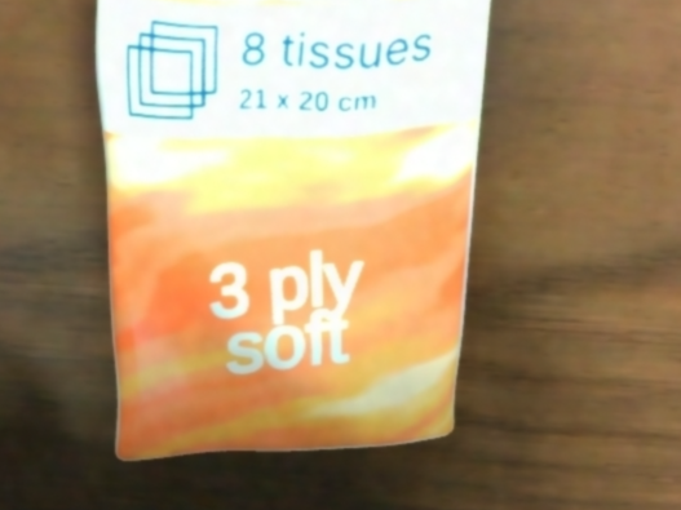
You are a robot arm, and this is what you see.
**Question:** Along the viewing direction, how far away is pixel x=115, y=85?
[1] 137 mm
[2] 238 mm
**Answer:** 1

**Question:** dist pixel x=204, y=26 to pixel x=98, y=291?
[1] 30 mm
[2] 65 mm
[3] 139 mm
[4] 296 mm
**Answer:** 2

**Question:** Camera distance of pixel x=471, y=29?
[1] 215 mm
[2] 142 mm
**Answer:** 2

**Question:** Estimate depth: pixel x=98, y=291.
[1] 107 mm
[2] 184 mm
[3] 317 mm
[4] 62 mm
**Answer:** 2

